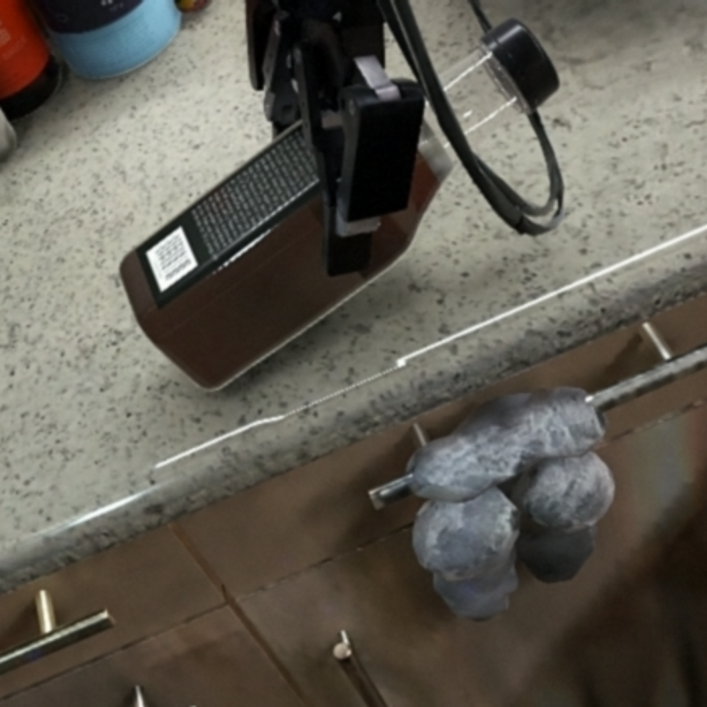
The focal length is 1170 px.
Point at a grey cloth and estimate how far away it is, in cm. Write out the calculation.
Location: (541, 510)
Endpoints: (412, 546), (598, 456)
Size in pixels = sqrt((598 - 412)**2 + (546 - 456)**2) = 207 px
Real size ~ 10.9 cm
Distance from the camera = focal length * real size / size in pixels = 1170 * 10.9 / 207 = 61.6 cm
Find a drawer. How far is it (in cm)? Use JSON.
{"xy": [225, 699], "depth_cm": 80.7}
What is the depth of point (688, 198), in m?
0.561
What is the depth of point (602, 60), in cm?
63.2
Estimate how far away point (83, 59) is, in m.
0.770
